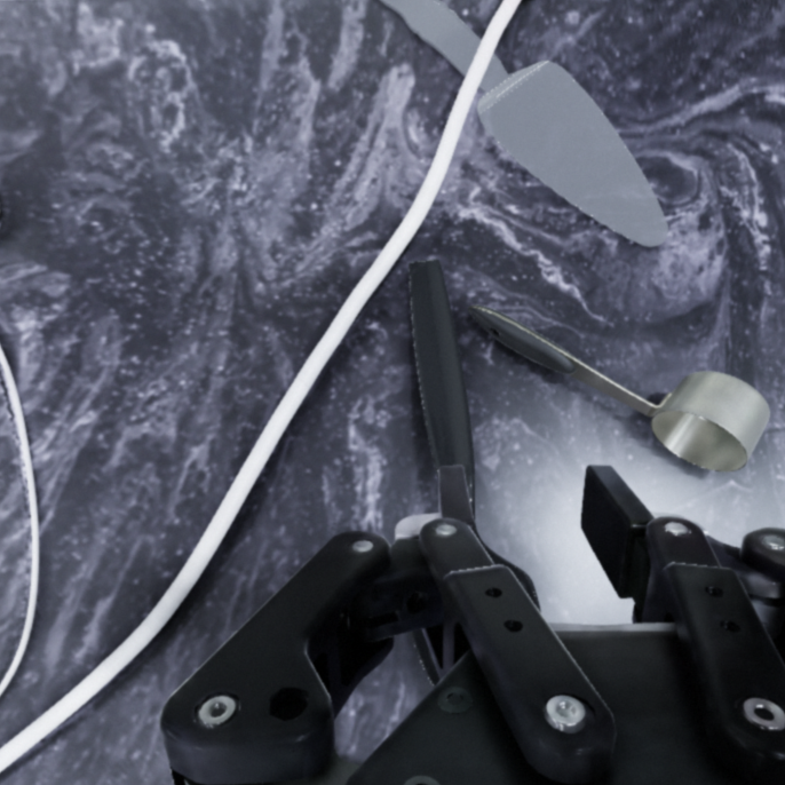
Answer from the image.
[request] What forward advance puts the fingertips level with the metal measuring cup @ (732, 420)? Spell it out.
[reply] sixty-five millimetres
[request] how about the grey serving utensil @ (579, 139), up or down from the tool axis in the gripper cam?
[reply] up
[request] How much do I need to move up or down, in my own frame, to center the gripper on point (20, 18)? Spell it out.
[reply] up by one hundred ninety-four millimetres
[request] Under 70 millimetres from my fingertips to the dark utensil @ (441, 411)? Reply YES or NO.
[reply] NO
[request] Along the line the hand is pointing, how far ahead of the fingertips does the grey serving utensil @ (579, 139) lie? Spell it out.
[reply] one hundred eighty-nine millimetres
